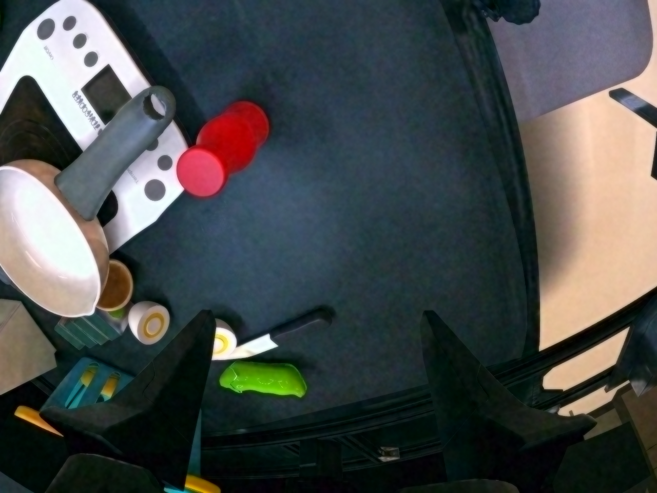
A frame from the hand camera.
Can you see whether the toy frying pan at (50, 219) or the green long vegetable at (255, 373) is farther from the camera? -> The green long vegetable
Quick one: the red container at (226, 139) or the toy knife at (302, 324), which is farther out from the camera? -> The toy knife
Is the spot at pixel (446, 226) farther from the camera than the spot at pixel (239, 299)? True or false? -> False
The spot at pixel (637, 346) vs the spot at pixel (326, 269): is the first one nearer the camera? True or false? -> False
